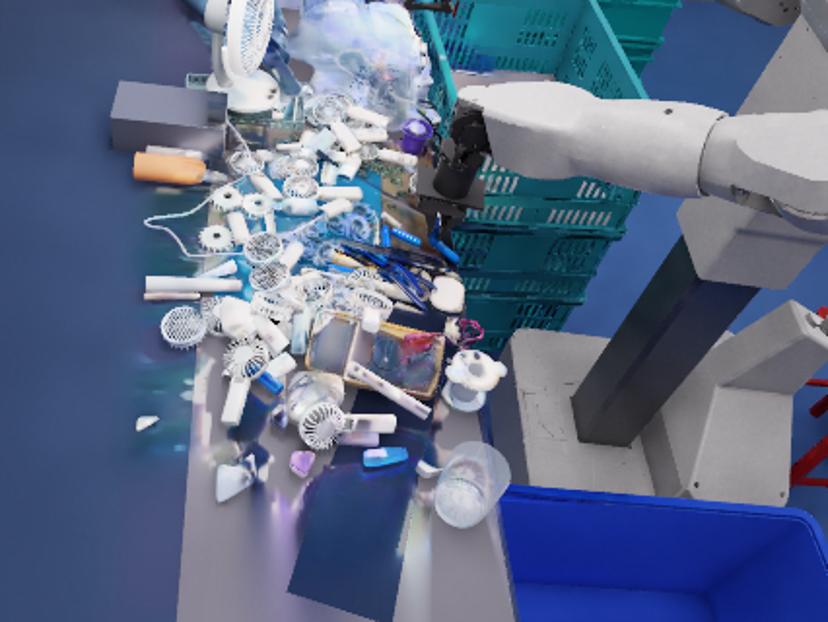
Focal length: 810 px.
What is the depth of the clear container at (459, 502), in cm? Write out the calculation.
True size ≈ 11.1 cm
Opposite edges: (452, 524), (491, 445)
Apparent size = √((491 - 452)² + (524 - 445)²) = 88 px
Distance = focal length × true size / apparent size = 810 × 11.1 / 88 = 102.2 cm
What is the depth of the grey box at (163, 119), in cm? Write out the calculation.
True size ≈ 19.3 cm
Opposite edges: (110, 114), (227, 127)
Apparent size = √((227 - 110)² + (127 - 114)²) = 118 px
Distance = focal length × true size / apparent size = 810 × 19.3 / 118 = 132.5 cm
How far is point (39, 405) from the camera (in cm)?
105.7
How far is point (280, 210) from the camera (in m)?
1.357
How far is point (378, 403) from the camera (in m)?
1.136
